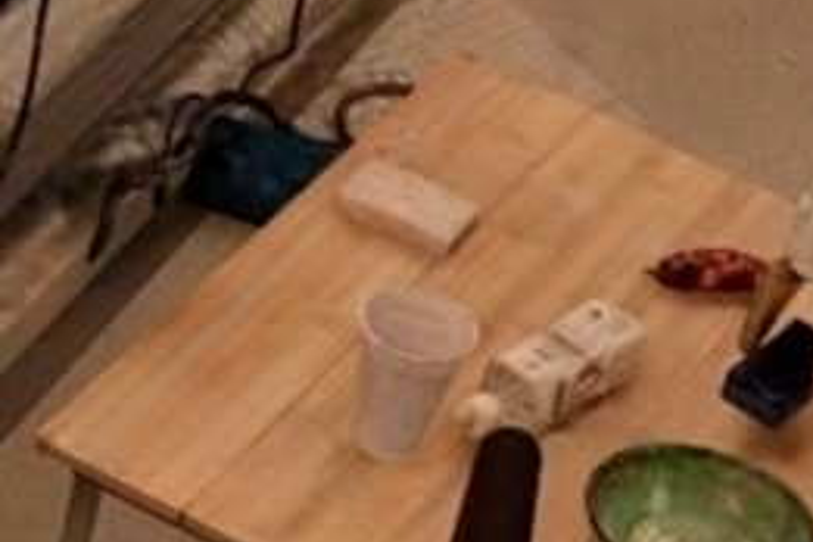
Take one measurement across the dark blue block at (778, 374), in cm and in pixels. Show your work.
True size ≈ 6.5 cm
Endpoints: (757, 349), (803, 404)
Apparent size = √((803 - 757)² + (404 - 349)²) = 72 px
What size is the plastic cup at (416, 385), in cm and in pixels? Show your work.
True size ≈ 14.2 cm
Endpoints: (414, 454), (420, 286)
Apparent size = √((420 - 414)² + (454 - 286)²) = 168 px
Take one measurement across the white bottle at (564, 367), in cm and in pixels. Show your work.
True size ≈ 7.2 cm
Endpoints: (543, 330), (584, 401)
Apparent size = √((584 - 543)² + (401 - 330)²) = 82 px
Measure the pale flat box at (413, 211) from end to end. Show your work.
True size ≈ 12.0 cm
Endpoints: (347, 180), (466, 236)
Apparent size = √((466 - 347)² + (236 - 180)²) = 132 px
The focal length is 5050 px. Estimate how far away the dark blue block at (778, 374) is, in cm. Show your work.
Distance from the camera = focal length × true size / apparent size = 5050 × 6.5 / 72 = 455.9 cm
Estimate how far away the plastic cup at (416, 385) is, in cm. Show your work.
Distance from the camera = focal length × true size / apparent size = 5050 × 14.2 / 168 = 426.8 cm
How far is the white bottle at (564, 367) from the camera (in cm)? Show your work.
Distance from the camera = focal length × true size / apparent size = 5050 × 7.2 / 82 = 443.4 cm
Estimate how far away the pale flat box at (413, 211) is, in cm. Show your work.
Distance from the camera = focal length × true size / apparent size = 5050 × 12.0 / 132 = 459.1 cm
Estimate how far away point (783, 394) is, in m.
4.371
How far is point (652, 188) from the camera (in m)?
4.722
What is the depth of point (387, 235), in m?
4.541
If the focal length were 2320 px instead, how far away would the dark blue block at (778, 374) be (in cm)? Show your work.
Distance from the camera = focal length × true size / apparent size = 2320 × 6.5 / 72 = 209.4 cm
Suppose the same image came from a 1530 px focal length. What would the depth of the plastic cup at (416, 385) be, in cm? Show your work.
Distance from the camera = focal length × true size / apparent size = 1530 × 14.2 / 168 = 129.3 cm
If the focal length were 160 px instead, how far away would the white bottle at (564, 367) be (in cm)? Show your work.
Distance from the camera = focal length × true size / apparent size = 160 × 7.2 / 82 = 14.0 cm
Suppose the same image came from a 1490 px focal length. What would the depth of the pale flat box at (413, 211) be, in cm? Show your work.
Distance from the camera = focal length × true size / apparent size = 1490 × 12.0 / 132 = 135.5 cm
